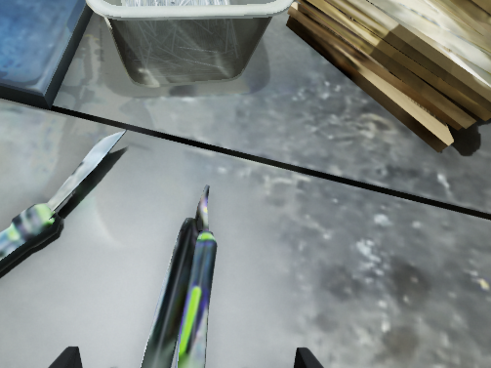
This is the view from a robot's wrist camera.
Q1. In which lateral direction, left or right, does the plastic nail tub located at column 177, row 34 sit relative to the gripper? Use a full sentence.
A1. With respect to the fingers, the plastic nail tub located at column 177, row 34 is located on the left.

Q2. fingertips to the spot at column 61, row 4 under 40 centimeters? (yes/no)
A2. yes

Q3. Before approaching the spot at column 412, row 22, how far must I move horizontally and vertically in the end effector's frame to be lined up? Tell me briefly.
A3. You'd move 14.1 centimeters right and 7.7 centimeters up.

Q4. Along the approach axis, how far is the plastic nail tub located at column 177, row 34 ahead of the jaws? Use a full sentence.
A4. Moving straight along its axis, the tool tip reaches the level of the plastic nail tub located at column 177, row 34 after 16.7 centimeters.

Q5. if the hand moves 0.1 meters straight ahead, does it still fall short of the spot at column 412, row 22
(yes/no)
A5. yes

